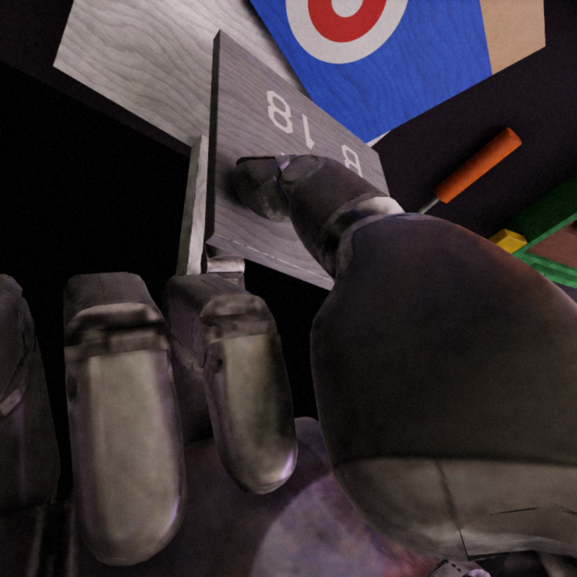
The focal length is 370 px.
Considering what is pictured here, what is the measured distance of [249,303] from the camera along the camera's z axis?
0.240ft

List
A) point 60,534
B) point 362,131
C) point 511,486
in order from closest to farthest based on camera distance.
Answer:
1. point 511,486
2. point 60,534
3. point 362,131

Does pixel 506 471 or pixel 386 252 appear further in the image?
pixel 386 252

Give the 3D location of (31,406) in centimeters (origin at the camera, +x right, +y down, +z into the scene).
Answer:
(-4.7, 2.2, 6.7)

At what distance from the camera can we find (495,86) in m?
0.29

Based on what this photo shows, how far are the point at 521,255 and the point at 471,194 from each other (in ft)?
0.32

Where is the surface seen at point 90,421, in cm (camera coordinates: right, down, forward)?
(-2.6, 1.7, 4.8)

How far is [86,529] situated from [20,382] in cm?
3.3

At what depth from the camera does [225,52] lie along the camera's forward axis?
0.16 meters

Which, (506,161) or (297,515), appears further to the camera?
(506,161)

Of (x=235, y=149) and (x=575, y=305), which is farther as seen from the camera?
(x=235, y=149)

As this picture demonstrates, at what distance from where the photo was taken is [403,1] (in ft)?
0.61

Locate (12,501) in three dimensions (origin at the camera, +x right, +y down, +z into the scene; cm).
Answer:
(-4.8, 3.7, 6.4)

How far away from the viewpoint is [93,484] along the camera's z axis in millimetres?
46

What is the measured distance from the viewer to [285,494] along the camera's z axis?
7.1 cm

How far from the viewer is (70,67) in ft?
0.69

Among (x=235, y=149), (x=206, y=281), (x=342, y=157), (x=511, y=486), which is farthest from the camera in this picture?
(x=342, y=157)

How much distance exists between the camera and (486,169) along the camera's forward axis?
0.33 m

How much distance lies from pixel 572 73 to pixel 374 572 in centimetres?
36.8

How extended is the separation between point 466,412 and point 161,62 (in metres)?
0.24

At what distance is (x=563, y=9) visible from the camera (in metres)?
0.24

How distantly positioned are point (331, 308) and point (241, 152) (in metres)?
0.10

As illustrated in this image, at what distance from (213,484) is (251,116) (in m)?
0.14
